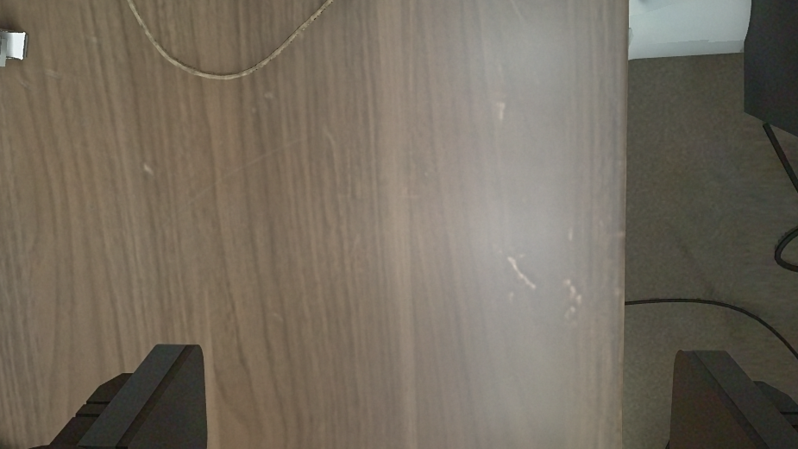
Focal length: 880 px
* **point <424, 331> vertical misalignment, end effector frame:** Down: 9.9 cm
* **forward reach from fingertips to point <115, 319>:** 29.1 cm
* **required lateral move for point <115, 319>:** Left
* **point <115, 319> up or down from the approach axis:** Down
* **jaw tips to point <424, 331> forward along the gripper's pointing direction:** 28.6 cm
